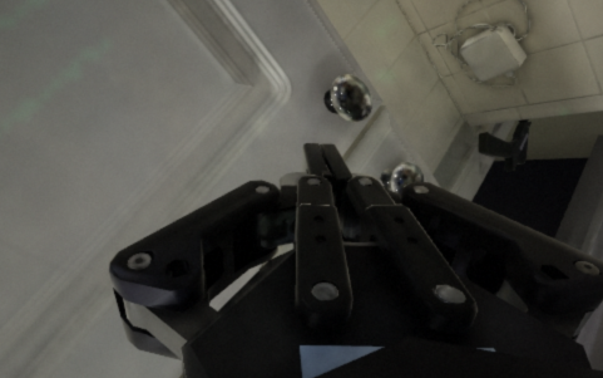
Estimate depth: the point at (577, 20). Report lengths in centimeters. Tell me briefly.
Answer:
58.2 cm from the camera.
What is the depth value of the white power adapter at (487, 57) (centimeters)? Tell me briefly.
Answer:
67.1 cm or so.
camera to the point at (591, 352) distance pls
Report lengths in centimeters. Tell me briefly.
Answer:
Roughly 125.1 cm.
From the camera, how far is the point at (21, 374) (centimeters)? Tell me briefly.
Answer:
Roughly 15.0 cm from the viewpoint.
